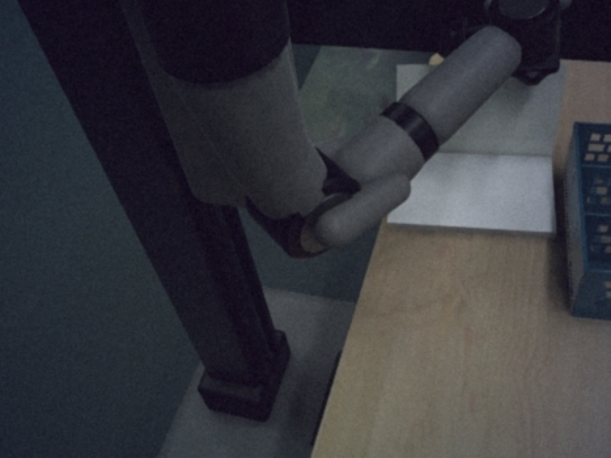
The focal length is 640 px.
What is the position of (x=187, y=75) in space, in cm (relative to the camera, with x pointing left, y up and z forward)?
(7.0, 9.2, 38.0)

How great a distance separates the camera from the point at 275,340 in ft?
3.855

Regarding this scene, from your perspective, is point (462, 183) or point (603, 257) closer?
point (603, 257)

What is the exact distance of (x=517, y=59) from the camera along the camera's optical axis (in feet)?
1.977

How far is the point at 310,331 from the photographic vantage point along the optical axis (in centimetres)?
132.2

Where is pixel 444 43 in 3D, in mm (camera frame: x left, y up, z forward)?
(-173, 231, 791)

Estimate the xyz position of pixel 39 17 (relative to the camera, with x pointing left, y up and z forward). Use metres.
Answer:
(0.260, 0.207, 0.623)

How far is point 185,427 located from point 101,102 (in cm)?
73.9

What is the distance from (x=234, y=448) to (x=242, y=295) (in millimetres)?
348

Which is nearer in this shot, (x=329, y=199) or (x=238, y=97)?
(x=238, y=97)

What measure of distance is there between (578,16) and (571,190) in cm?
134.8

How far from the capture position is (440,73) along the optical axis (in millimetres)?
593

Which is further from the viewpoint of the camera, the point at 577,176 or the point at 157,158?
the point at 577,176

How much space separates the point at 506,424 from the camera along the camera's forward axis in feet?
2.260

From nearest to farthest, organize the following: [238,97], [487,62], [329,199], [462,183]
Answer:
[238,97] < [329,199] < [487,62] < [462,183]

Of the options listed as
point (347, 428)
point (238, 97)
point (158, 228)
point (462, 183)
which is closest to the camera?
point (238, 97)

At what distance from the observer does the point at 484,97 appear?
0.600 metres

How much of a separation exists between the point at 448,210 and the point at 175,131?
414mm

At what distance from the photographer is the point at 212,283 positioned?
919 millimetres

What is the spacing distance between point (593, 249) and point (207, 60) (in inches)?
24.99

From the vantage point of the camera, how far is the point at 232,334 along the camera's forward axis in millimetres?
1023

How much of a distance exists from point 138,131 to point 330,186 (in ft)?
0.944

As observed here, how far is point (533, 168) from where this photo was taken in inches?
35.91
